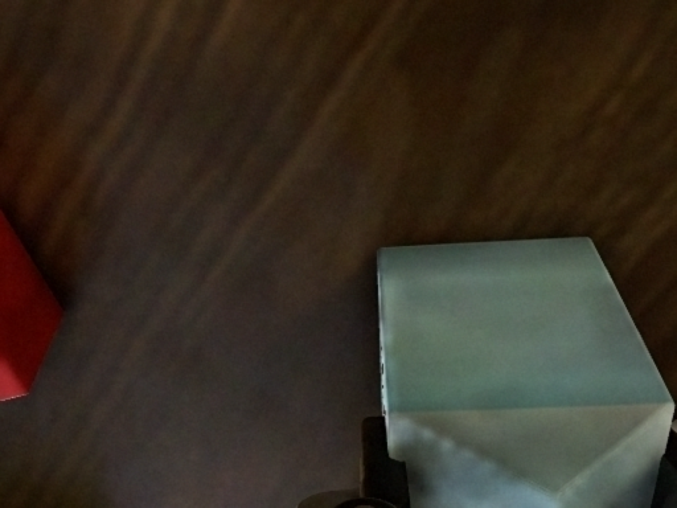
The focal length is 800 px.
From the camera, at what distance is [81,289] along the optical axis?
0.18 m

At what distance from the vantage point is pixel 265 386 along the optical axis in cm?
20.1

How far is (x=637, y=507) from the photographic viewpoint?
140mm

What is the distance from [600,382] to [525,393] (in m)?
0.01

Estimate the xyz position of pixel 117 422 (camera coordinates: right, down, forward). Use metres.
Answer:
(-0.058, 0.044, 0.207)

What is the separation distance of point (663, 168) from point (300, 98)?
78 mm

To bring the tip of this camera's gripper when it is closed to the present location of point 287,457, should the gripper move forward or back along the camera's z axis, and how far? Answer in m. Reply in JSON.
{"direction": "forward", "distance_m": 0.051}

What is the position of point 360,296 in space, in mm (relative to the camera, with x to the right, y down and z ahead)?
(5, 10, 186)

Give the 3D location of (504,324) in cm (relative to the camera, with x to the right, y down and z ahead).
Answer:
(3.2, 1.4, 15.3)

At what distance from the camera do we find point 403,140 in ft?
0.54

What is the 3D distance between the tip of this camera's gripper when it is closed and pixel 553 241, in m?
0.05

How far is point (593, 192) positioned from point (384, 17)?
0.06 metres

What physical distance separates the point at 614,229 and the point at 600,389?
0.05 m

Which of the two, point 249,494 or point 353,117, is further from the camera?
point 249,494

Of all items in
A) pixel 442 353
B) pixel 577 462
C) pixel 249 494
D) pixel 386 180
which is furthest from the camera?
pixel 249 494

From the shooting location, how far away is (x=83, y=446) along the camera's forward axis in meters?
0.21

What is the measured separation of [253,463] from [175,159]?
92mm

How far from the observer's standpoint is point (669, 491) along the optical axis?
0.14 m

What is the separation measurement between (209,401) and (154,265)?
0.141 feet

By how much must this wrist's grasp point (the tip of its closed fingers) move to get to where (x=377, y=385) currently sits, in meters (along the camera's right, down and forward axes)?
(-0.024, -0.008, 0.037)

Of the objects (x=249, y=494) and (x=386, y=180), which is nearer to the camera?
(x=386, y=180)

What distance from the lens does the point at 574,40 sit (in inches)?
6.04

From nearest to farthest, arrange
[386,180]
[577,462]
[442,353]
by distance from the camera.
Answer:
[577,462]
[442,353]
[386,180]

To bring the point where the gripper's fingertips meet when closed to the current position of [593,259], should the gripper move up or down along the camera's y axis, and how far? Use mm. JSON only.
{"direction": "up", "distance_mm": 40}

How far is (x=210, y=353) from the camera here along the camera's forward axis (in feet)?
0.64

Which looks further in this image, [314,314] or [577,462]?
[314,314]

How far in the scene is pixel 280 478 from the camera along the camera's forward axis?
0.22 meters
